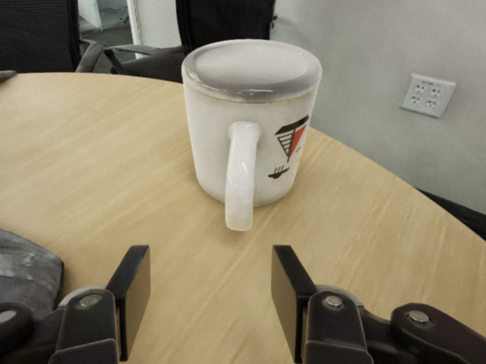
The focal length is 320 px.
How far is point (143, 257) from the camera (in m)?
0.113
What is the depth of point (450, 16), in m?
0.900
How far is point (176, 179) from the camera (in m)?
0.281
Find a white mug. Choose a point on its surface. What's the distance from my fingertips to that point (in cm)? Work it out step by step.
Where the fingertips would meet: pixel (211, 265), depth ≈ 13.0 cm
White mug: pixel (261, 92), depth ≈ 18.7 cm
Ahead = object depth − fingertip depth = 18.7 − 13.0 = 5.7 cm
Right of the fingertips ≈ 3.0 cm
Down from the fingertips ≈ -8.2 cm
Straight-line distance = √(ahead² + right² + down²) = √(5.7² + 3.0² + (-8.2)²) = 10.4 cm
